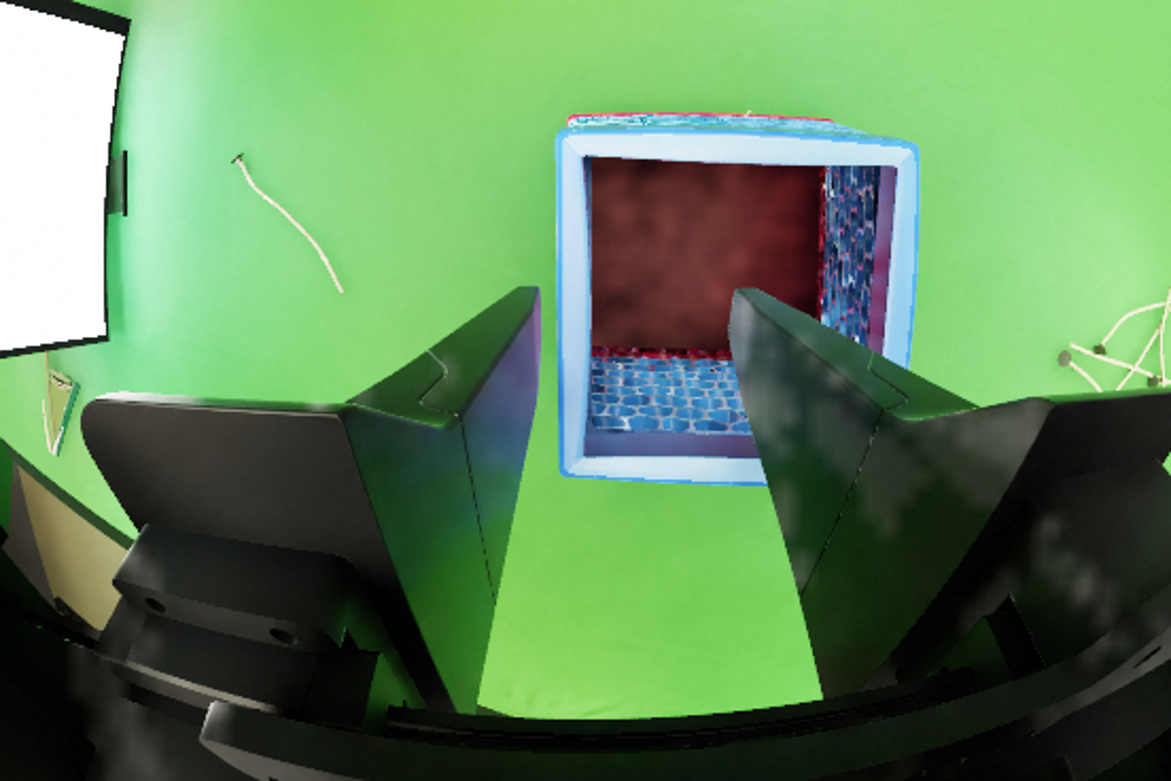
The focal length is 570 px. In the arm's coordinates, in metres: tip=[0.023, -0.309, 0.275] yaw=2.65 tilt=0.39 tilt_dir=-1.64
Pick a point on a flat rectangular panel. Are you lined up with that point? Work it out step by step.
Flat rectangular panel: pixel (18, 124)
Where the gripper would land: (662, 261)
Gap right in the picture ~ -0.422 m
Gap up in the picture ~ 0.120 m
Picture right, in the arm's axes = (cos(yaw), sin(yaw)) = (cos(2.65), sin(2.65)) = (-0.882, 0.472)
Picture up, in the arm's axes = (-sin(yaw), cos(yaw)) = (-0.472, -0.882)
Move = gap right * picture right + gap up * picture up = -0.422 * (-0.882, 0.472) + 0.120 * (-0.472, -0.882) = (0.316, -0.305) m
Goal = tip + move = (0.023, -0.309) + (0.316, -0.305) = (0.339, -0.614) m
Distance to move = sqrt(0.316**2 + (-0.305)**2) = 0.439 m
Lined up (within 0.02 m)? 0.439 >= 0.02, so no
